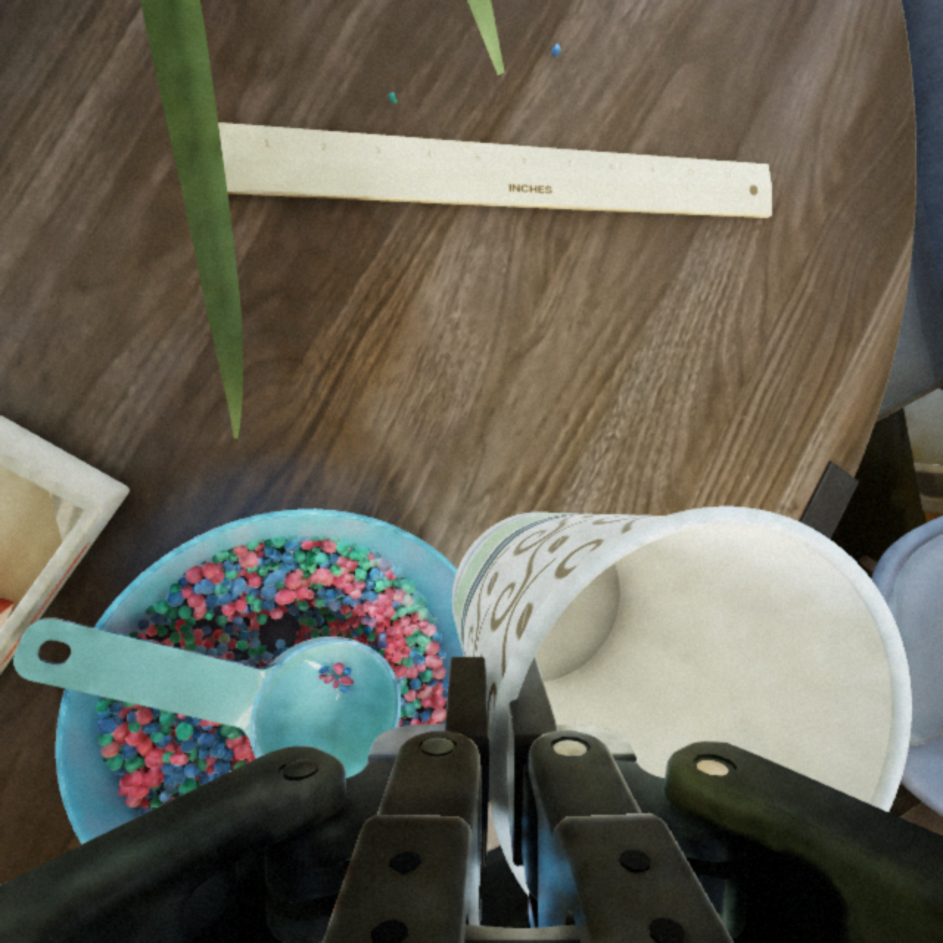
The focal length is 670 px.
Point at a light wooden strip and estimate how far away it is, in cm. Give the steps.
Position in the image: (638, 177)
Edge pixels: (492, 206), (496, 144)
Apparent size = √((496 - 492)² + (206 - 144)²) = 62 px
Real size ≈ 3.1 cm
Depth = focal length × real size / apparent size = 670 × 3.1 / 62 = 33.5 cm
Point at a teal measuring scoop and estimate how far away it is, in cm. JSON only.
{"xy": [308, 684], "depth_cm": 29.7}
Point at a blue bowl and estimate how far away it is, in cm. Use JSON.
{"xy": [408, 557], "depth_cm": 29.4}
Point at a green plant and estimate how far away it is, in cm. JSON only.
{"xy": [180, 41], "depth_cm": 15.3}
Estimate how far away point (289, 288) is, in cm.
31.6
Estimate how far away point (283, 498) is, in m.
0.324
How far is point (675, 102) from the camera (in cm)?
37.2
